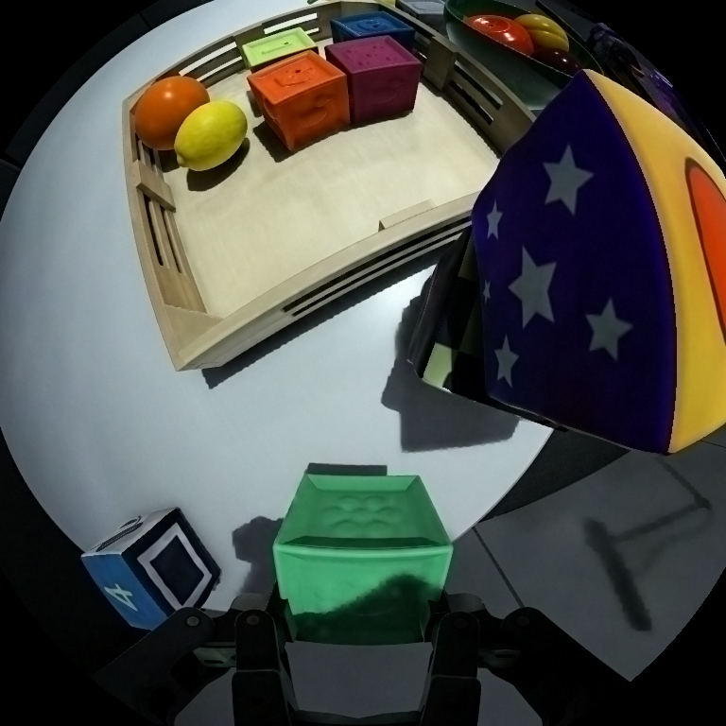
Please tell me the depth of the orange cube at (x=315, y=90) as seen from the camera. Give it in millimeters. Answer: 127 mm
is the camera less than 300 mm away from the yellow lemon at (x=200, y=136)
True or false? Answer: true
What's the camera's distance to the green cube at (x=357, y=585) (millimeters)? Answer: 71 mm
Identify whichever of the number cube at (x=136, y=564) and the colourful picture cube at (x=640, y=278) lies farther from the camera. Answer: the number cube
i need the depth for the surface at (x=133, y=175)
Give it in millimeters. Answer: 125 mm
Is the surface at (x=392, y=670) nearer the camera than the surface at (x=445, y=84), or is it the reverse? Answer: the surface at (x=445, y=84)
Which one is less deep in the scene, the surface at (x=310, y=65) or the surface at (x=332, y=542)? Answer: the surface at (x=332, y=542)
